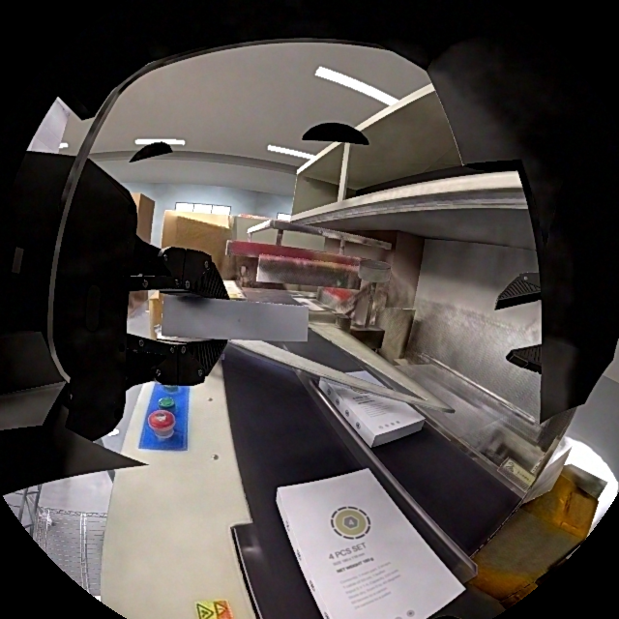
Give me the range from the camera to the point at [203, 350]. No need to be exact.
16 cm
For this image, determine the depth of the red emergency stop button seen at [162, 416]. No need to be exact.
28 cm
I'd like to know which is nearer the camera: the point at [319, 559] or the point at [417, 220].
the point at [319, 559]
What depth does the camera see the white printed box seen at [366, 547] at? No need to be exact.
15 cm
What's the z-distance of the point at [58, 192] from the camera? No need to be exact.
3 cm
